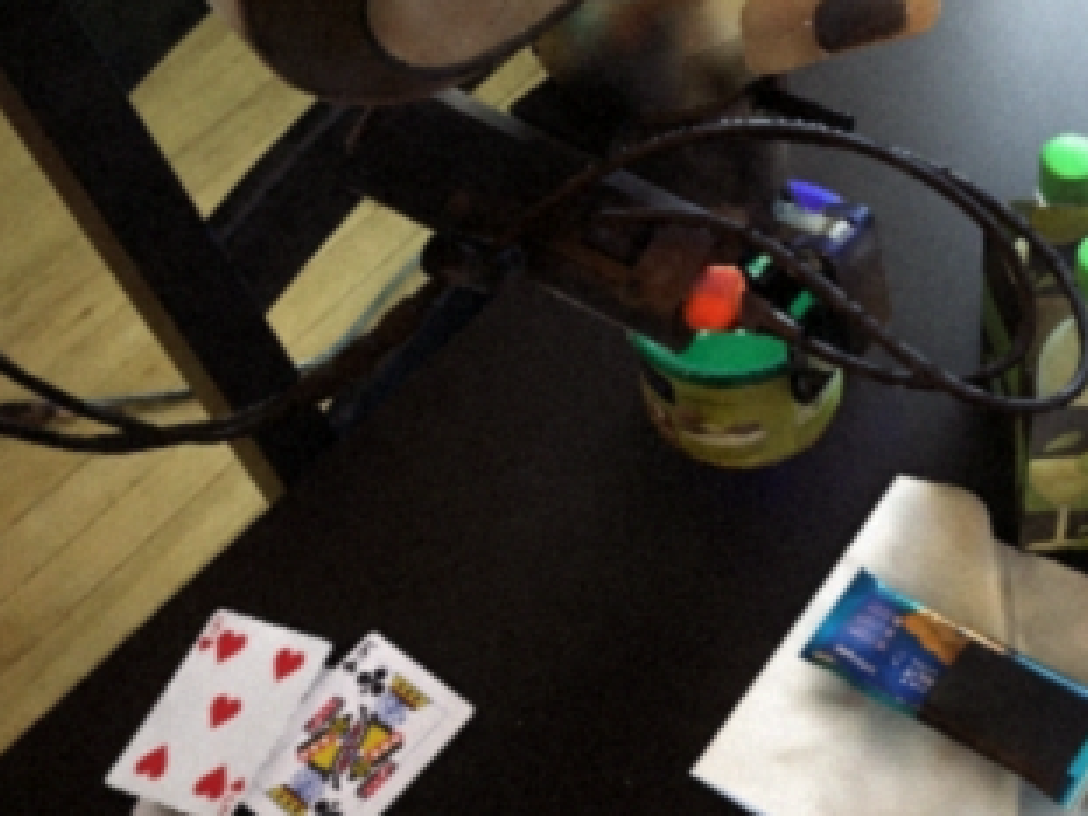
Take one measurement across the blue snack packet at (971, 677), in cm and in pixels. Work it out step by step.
Real size ≈ 4.6 cm
Opposite edges: (939, 735), (993, 639)
Size in pixels = √((993 - 939)² + (735 - 639)²) = 110 px
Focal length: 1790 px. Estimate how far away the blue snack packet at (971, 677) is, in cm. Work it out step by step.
Distance from the camera = focal length · real size / size in pixels = 1790 · 4.6 / 110 = 74.9 cm
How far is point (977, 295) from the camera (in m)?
0.873
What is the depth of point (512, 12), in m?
0.467
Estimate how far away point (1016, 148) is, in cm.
93.1
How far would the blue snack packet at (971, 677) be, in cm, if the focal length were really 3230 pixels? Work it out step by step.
Distance from the camera = focal length · real size / size in pixels = 3230 · 4.6 / 110 = 135.1 cm
